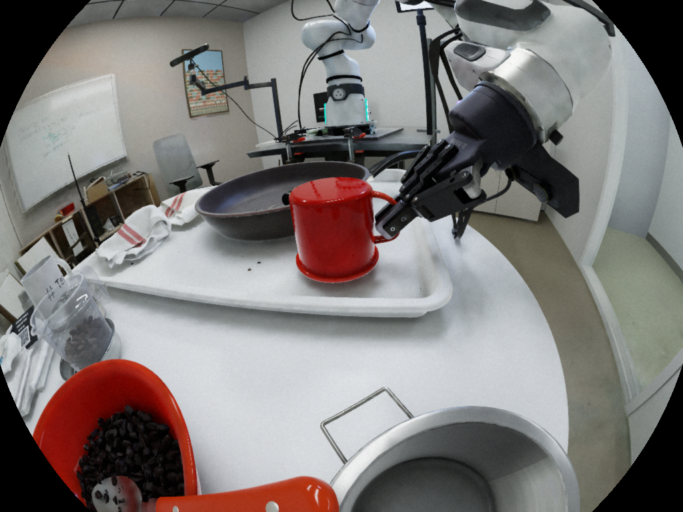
**Question:** Is distance camera to the striped towel at 151,229 smaller than 20 cm?
**Answer:** no

**Question:** Which is closer to the camera if you compare the red cup at 329,229 and the point at 330,425?
**Answer:** the point at 330,425

**Question:** If you measured straight from the point at 330,425 to the striped towel at 151,229 with a ruler, what would you get?
**Answer:** 46.0 cm

